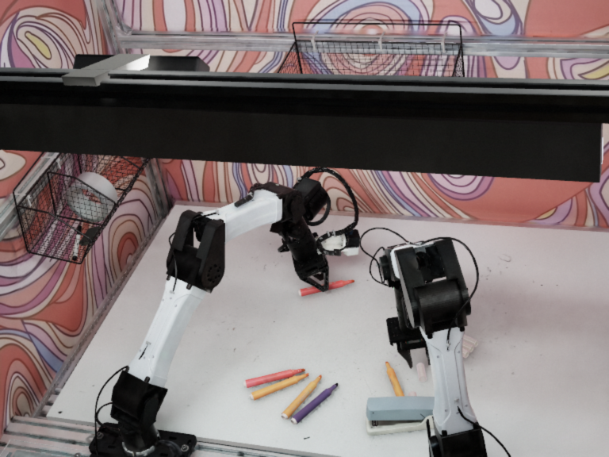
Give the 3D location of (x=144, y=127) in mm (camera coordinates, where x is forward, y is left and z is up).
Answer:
(1145, 173, 109)

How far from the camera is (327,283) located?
2.24 metres

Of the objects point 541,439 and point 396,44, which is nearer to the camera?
point 541,439

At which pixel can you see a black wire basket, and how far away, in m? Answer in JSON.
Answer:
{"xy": [57, 158], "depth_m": 2.136}

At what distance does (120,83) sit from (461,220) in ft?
4.66

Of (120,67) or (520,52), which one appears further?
(520,52)

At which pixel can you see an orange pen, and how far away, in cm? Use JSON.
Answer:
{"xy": [285, 415], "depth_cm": 199.2}

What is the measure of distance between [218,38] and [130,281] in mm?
582

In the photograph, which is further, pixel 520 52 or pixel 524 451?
pixel 520 52

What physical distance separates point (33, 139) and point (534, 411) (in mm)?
1111

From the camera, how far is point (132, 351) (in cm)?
221.6

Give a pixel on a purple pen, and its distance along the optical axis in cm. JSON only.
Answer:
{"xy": [308, 406], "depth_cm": 199.8}

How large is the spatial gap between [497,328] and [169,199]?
94.6cm

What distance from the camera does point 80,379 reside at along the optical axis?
2.17 metres

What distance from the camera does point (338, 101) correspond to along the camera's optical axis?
41.67 inches

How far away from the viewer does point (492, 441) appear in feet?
6.19

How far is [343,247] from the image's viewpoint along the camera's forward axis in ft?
7.18

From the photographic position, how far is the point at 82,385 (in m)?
2.16

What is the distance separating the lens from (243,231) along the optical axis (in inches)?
78.76

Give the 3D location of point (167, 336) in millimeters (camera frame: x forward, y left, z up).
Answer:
(1912, 247, -196)

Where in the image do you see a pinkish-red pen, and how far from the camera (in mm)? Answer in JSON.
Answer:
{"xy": [275, 377], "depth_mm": 2076}
